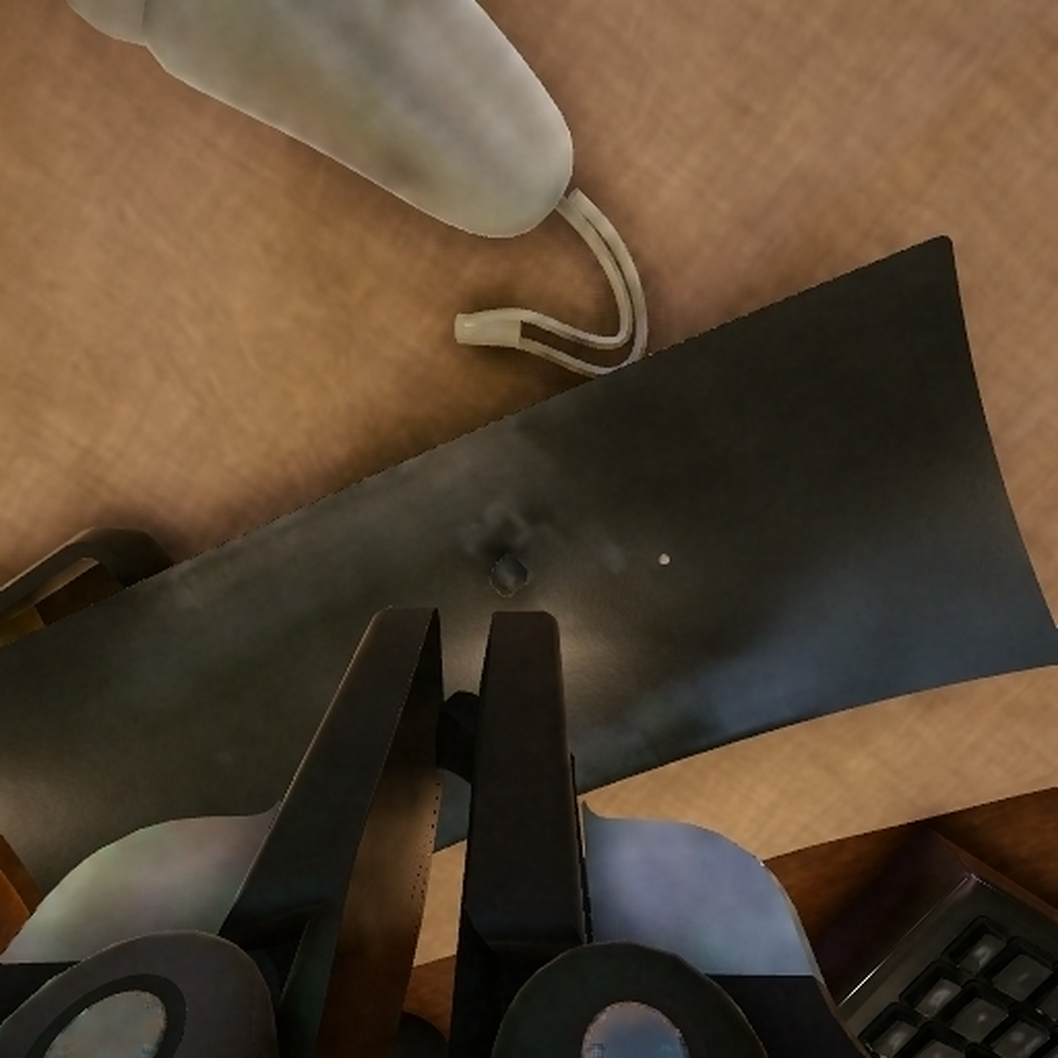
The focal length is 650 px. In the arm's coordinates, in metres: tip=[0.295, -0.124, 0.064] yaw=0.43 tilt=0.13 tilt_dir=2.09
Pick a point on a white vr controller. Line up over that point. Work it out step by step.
White vr controller: pixel (494, 135)
Going straight down, the gripper lands at: (508, 514)
Error right in the picture: about -0.002 m
Error up in the picture: about 0.081 m
Picture right, in the arm's axes = (cos(yaw), sin(yaw)) = (cos(0.43), sin(0.43)) = (0.909, 0.417)
Picture up, in the arm's axes = (-sin(yaw), cos(yaw)) = (-0.417, 0.909)
Move = error right * picture right + error up * picture up = -0.002 * (0.909, 0.417) + 0.081 * (-0.417, 0.909) = (-0.036, 0.073) m
Goal = tip + move = (0.295, -0.124) + (-0.036, 0.073) = (0.259, -0.051) m
Length of the move = sqrt((-0.036)^2 + 0.073^2) = 0.081 m
Lined up already (within 0.02 m)? 0.081 >= 0.02, so no
